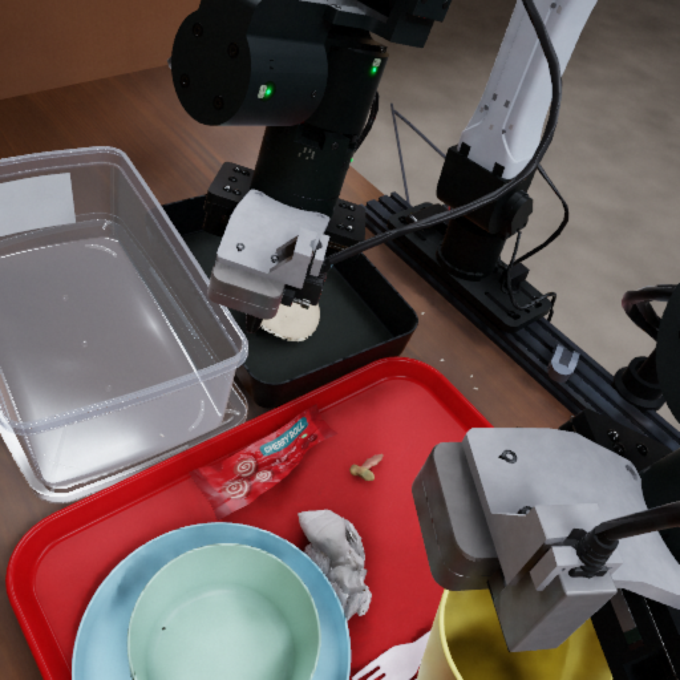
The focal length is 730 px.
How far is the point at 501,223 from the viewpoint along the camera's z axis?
0.704 metres

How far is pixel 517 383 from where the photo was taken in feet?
2.414

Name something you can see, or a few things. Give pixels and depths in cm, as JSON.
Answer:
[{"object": "crumpled white napkin", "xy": [341, 538], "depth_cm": 55.5}, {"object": "red snack wrapper", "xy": [276, 464], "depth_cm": 61.2}]

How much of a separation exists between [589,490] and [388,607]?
0.362 metres

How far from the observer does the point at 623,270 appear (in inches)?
84.91

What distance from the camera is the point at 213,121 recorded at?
366 millimetres

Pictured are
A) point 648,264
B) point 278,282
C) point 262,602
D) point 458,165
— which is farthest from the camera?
point 648,264

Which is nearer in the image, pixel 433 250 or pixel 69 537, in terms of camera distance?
pixel 69 537

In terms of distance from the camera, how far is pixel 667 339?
17.8 centimetres

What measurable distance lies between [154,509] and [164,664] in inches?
5.23

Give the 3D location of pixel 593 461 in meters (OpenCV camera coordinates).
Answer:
(0.083, 0.040, 0.240)

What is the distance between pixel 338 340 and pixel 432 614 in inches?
11.15

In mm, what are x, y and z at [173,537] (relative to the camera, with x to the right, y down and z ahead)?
(-125, 147, 544)

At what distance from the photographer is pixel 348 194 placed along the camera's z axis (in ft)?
2.980

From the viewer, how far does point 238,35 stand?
34.4 cm

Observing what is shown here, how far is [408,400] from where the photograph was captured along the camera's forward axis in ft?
2.275

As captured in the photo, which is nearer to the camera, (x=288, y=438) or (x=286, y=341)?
(x=288, y=438)

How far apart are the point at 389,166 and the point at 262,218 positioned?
6.524 ft
